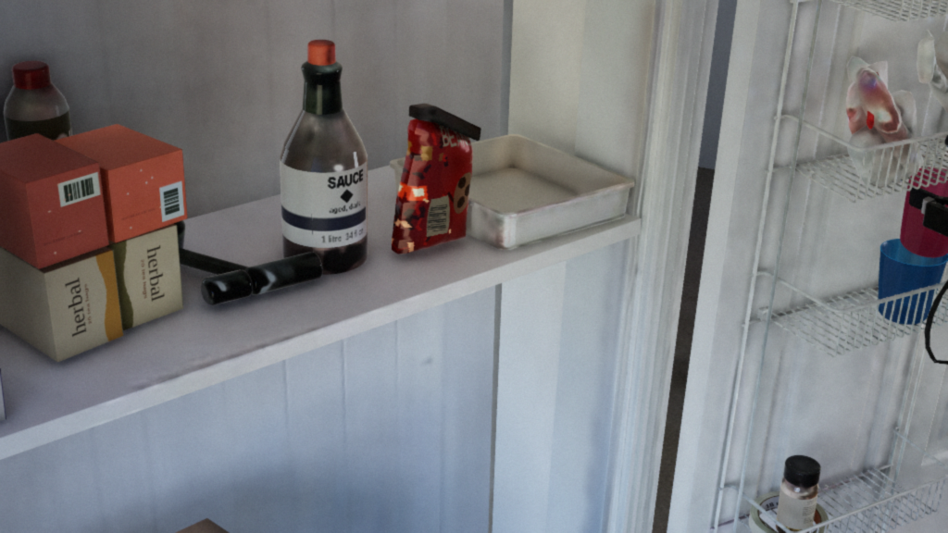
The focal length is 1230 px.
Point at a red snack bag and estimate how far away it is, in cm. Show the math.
Position in the image: (437, 179)
Edges: (426, 248), (446, 112)
Apparent size = √((446 − 426)² + (248 − 112)²) = 137 px
Real size ≈ 14.6 cm
Distance from the camera = focal length × real size ÷ apparent size = 1230 × 14.6 ÷ 137 = 131.1 cm
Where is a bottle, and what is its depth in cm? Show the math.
Position in the image: (334, 179)
Edges: (322, 39), (324, 274)
Apparent size = √((324 − 322)² + (274 − 39)²) = 235 px
Real size ≈ 23.2 cm
Distance from the camera = focal length × real size ÷ apparent size = 1230 × 23.2 ÷ 235 = 121.4 cm
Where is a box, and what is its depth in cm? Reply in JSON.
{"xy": [38, 212], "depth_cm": 101.6}
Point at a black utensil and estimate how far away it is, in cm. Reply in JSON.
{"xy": [237, 279], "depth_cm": 116.9}
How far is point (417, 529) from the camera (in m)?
1.782
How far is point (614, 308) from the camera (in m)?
1.441
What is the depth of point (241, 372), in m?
1.099
